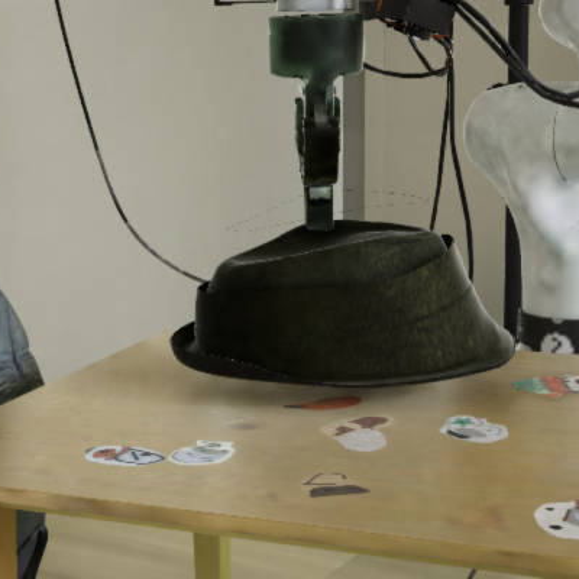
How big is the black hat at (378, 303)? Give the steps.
Physical size ≈ 22.2 cm
Edge pixels: (195, 303), (480, 303)
Size in pixels = 480 - 195 = 285 px
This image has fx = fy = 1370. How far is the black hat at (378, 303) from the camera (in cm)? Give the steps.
Depth = focal length * physical size / size in pixels = 1370 * 22.2 / 285 = 106.7 cm
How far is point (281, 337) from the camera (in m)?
1.032
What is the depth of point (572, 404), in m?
1.014
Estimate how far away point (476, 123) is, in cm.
149.2
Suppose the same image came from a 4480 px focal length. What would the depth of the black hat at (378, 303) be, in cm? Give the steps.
Depth = focal length * physical size / size in pixels = 4480 * 22.2 / 285 = 349.0 cm
